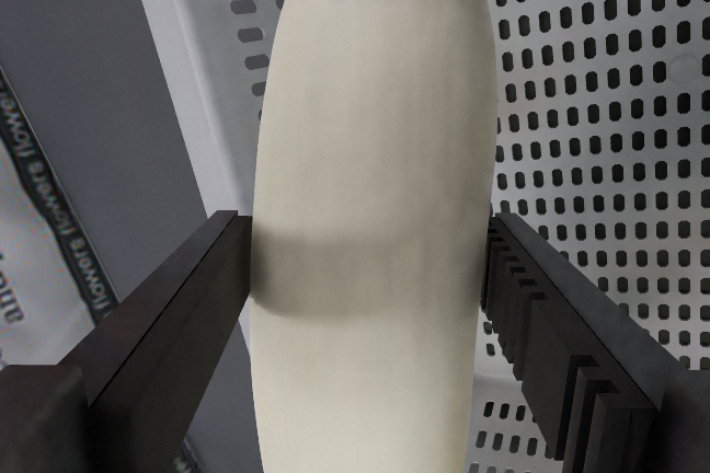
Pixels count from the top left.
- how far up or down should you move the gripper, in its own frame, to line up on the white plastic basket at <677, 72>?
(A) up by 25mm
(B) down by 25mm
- A
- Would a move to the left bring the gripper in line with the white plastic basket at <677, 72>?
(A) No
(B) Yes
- A
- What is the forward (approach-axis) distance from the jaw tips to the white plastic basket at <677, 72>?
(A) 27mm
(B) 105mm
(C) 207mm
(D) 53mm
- B
